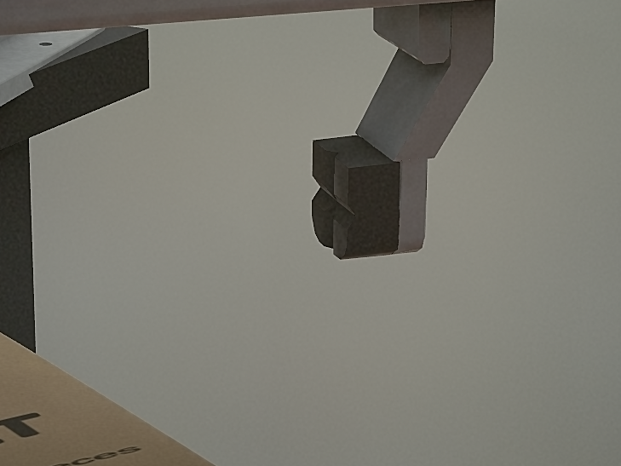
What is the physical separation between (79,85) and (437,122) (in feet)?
2.253

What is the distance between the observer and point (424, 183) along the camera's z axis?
43.6 centimetres

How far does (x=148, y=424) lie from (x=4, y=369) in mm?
46

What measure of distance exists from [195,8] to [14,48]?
707 mm

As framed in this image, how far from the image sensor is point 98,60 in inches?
43.97

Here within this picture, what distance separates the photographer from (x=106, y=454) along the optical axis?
1.778 ft

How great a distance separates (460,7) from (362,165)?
0.031 m

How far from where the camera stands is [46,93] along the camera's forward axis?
42.76 inches

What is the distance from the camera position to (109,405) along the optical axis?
0.568 meters

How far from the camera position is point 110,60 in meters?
1.125

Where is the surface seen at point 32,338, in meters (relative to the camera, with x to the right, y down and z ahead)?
(-0.123, 0.047, 1.134)

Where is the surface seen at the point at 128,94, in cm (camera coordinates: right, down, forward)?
(-8.2, -6.2, 114.2)

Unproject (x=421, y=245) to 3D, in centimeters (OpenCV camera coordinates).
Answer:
(1.9, 0.2, 44.1)

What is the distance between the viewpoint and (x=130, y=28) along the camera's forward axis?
1.149 metres

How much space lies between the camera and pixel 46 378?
58.2cm

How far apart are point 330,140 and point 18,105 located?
63.7 cm

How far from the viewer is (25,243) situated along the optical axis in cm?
111.8
